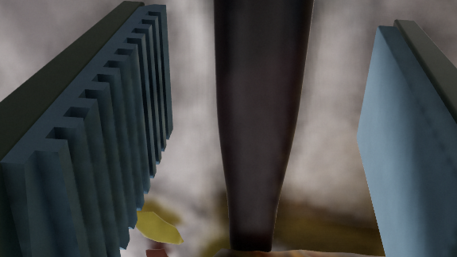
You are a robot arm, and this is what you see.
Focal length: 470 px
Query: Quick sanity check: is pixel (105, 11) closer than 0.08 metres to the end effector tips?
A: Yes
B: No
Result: A
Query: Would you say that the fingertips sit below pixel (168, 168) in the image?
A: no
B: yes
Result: A
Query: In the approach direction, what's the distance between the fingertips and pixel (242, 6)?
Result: 0.009 metres
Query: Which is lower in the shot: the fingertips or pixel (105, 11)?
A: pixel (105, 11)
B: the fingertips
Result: B
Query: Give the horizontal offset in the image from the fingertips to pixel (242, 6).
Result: left: 0.004 metres
